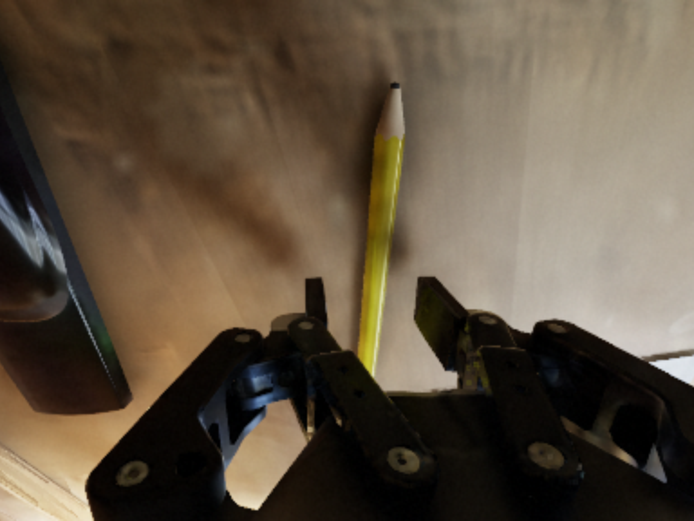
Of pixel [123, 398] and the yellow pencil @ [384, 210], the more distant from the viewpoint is pixel [123, 398].
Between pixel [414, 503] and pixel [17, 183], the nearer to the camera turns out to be pixel [414, 503].
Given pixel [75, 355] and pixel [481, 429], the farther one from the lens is pixel [75, 355].
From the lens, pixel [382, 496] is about 69 millimeters away.
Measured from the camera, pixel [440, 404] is 95 millimeters away.
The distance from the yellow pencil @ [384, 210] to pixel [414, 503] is 101 millimeters.
